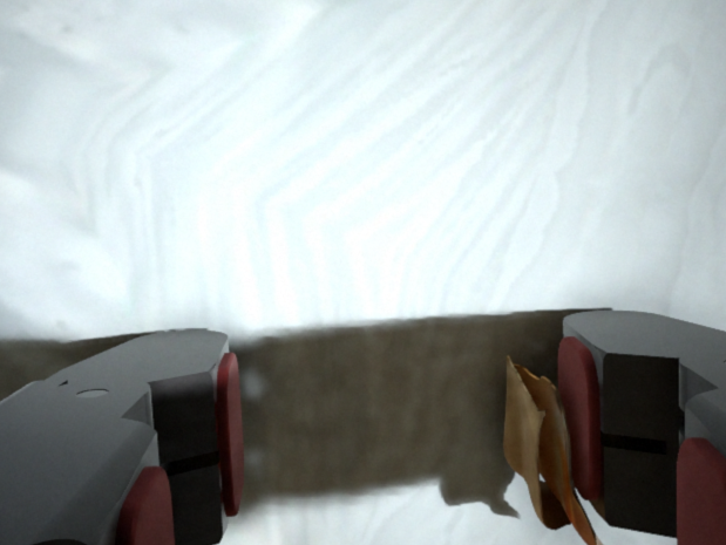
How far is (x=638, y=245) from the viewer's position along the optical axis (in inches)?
8.83

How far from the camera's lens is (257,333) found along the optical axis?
0.222 m

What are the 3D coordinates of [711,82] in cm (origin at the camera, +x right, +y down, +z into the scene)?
(9.2, -5.0, 22.1)

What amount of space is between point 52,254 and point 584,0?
0.155m

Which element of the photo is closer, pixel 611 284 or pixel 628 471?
pixel 628 471

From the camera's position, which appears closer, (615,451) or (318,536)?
(615,451)

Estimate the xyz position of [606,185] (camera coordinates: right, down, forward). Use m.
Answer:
(0.065, -0.023, 0.223)

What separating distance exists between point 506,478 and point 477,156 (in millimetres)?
89

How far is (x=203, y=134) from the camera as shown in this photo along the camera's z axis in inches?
8.53

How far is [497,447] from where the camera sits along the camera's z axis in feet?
0.751

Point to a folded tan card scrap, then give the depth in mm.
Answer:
[531,457], 198 mm

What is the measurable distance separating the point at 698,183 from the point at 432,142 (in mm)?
71

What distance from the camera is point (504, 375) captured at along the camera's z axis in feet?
0.740

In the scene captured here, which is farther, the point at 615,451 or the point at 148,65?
the point at 148,65

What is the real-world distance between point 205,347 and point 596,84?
122 millimetres

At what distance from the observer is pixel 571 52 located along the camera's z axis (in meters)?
0.219

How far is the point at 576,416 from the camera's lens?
0.619ft

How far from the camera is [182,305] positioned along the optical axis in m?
0.219
